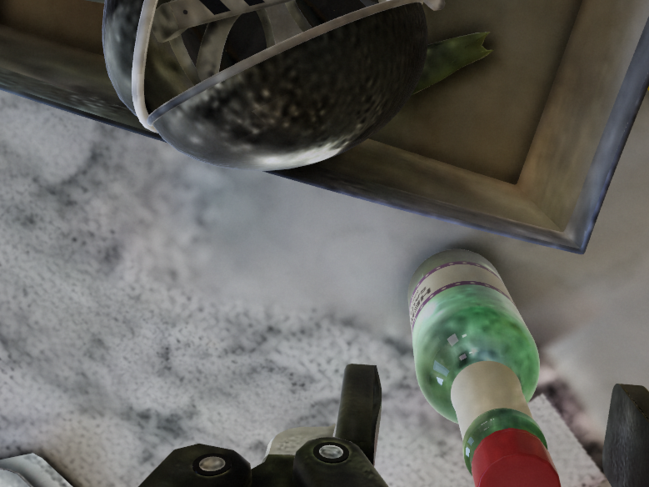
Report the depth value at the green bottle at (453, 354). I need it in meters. 0.266 m
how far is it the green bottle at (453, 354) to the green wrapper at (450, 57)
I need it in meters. 0.143 m
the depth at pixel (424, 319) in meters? 0.296 m
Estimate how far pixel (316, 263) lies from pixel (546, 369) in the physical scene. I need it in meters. 0.133 m
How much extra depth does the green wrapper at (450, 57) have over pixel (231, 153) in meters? 0.131 m
